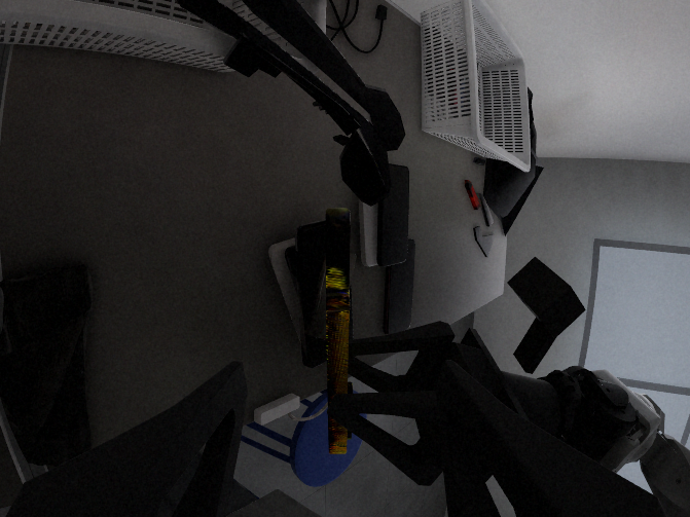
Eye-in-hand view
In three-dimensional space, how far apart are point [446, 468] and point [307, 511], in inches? Somewhere around 17.9 in.
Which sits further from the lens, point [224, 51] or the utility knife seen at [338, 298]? It's point [224, 51].
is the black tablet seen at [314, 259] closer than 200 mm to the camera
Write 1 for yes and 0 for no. 0
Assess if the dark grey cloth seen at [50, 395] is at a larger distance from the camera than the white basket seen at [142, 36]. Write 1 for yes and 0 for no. 1
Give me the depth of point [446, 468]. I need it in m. It's roughly 0.096 m from the lens.
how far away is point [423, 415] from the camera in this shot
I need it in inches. 7.4 in from the camera.
